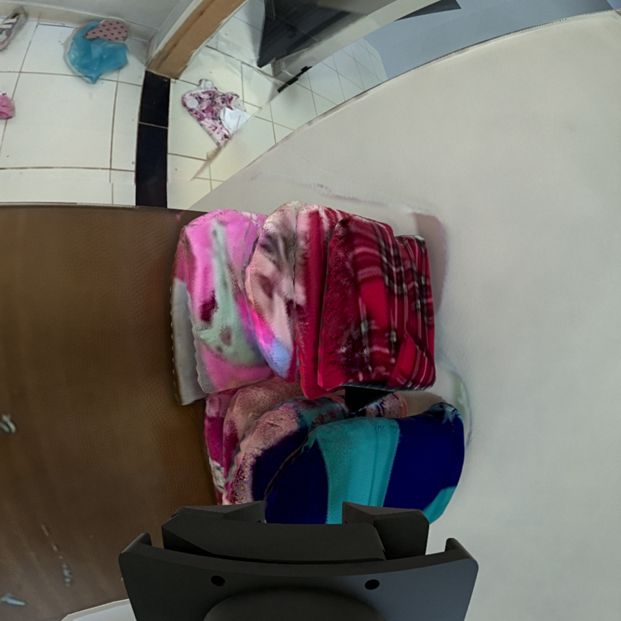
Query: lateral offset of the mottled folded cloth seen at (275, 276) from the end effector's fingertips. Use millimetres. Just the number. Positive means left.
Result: 21
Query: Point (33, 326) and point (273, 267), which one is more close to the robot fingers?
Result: point (273, 267)
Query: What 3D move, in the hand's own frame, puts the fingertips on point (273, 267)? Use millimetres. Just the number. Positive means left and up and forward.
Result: [22, 154, 50]
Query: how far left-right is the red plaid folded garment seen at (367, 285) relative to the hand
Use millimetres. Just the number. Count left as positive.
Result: -43
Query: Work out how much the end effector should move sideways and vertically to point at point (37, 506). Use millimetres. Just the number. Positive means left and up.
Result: [225, -49]
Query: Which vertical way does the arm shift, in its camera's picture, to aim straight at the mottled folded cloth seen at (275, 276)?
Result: up
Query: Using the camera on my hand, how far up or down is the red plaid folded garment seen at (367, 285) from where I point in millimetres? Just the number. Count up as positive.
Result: 138
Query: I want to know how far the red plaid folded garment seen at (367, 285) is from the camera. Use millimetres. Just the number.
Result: 216
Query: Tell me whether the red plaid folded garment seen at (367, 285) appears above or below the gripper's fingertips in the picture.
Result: above
